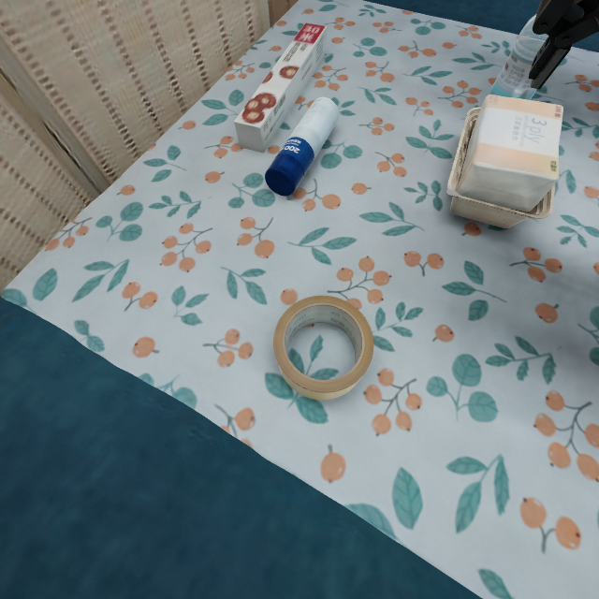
Guess how far the yellow tape roll at x=358, y=332 is from the lens.
It's about 312mm away.

Guess how far the tissue box at x=500, y=152 is from the lens.
It's about 362mm away.

Guess how far pixel x=231, y=94 is from the lens.
It's about 564mm away.

Guess how far pixel x=84, y=73 is from the lens.
It's about 533mm away.

Guess how far pixel x=191, y=255 is from the lens.
It's about 411mm away.

Guess how far pixel x=173, y=344 is from the lens.
It's about 356mm away.

Based on this photo, what's the distance between pixel x=265, y=299 and the tissue box at x=500, y=152?
Around 326mm, point to point.

